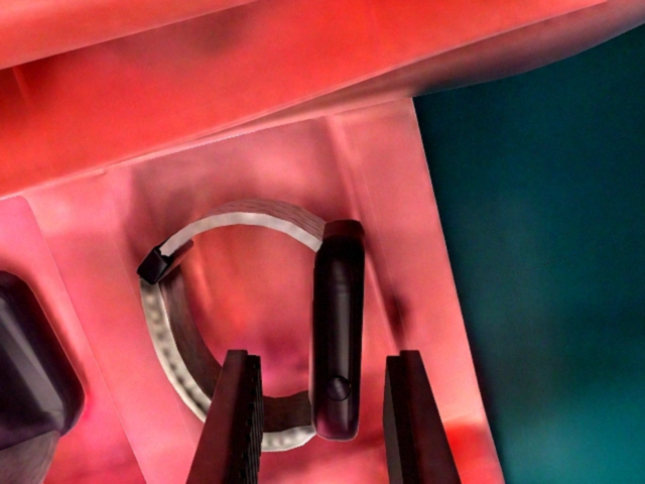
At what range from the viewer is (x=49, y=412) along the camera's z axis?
0.182 m

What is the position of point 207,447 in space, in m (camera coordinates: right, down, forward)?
(-0.021, 0.038, 0.120)

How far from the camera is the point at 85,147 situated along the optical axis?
0.090m

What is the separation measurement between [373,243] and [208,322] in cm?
6.0

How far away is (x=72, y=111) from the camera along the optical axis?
88mm

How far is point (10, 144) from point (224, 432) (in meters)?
0.065

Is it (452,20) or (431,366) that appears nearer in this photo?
(452,20)

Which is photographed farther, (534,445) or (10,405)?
(534,445)

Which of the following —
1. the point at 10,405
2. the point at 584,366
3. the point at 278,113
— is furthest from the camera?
the point at 584,366

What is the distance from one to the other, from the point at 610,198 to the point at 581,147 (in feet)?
0.064

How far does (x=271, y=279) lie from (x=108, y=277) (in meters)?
0.049

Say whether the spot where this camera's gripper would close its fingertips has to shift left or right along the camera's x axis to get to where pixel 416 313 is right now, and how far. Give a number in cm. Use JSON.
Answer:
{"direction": "right", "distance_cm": 2.4}

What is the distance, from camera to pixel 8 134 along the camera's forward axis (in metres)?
0.089

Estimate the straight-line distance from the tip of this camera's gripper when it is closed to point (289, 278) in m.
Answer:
0.048

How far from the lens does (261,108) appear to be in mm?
92

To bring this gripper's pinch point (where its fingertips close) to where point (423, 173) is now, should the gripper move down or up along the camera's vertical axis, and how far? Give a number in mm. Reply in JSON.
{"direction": "up", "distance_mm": 51}

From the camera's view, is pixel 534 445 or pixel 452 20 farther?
pixel 534 445

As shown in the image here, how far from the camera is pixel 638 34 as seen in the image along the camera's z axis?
0.623 feet

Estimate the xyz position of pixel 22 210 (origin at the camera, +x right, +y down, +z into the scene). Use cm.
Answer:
(-8.4, -0.9, 18.0)

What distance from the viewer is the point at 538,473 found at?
23.0 cm

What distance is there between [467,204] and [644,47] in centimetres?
6.9

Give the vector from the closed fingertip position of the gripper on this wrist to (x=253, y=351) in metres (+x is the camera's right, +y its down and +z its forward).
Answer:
(-0.021, -0.001, 0.046)

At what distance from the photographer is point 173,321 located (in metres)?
0.161

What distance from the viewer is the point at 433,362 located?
0.561ft

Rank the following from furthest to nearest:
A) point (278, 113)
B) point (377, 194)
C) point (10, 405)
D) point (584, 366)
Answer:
point (584, 366)
point (10, 405)
point (377, 194)
point (278, 113)

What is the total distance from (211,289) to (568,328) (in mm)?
119

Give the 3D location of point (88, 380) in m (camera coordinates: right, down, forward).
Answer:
(-0.071, 0.042, 0.196)
